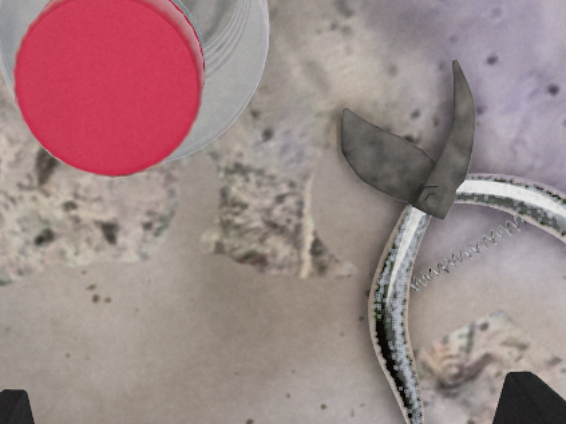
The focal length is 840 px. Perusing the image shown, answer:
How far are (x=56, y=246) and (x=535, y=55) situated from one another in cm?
21.3

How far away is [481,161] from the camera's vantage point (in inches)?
14.13

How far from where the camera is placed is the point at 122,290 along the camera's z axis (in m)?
0.365

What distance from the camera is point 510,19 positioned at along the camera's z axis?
13.33 inches

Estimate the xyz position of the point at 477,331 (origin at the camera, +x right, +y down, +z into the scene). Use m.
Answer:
(0.089, 0.055, 0.389)

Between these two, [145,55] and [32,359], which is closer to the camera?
[145,55]

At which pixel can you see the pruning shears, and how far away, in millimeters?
(424,181), 350 millimeters

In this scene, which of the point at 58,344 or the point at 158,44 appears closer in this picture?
the point at 158,44

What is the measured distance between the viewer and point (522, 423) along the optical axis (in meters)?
0.098

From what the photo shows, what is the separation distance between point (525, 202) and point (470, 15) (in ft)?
0.261

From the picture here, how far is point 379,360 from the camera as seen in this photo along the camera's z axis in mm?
379

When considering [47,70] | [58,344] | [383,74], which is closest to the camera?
[47,70]

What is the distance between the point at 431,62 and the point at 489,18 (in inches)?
1.07

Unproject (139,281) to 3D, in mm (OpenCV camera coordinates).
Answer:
(-63, 30, 364)

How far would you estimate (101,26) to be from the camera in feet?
0.437

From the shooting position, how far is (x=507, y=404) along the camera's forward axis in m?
0.103

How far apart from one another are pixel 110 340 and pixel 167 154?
247 millimetres

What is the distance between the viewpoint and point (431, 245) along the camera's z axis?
1.217 ft
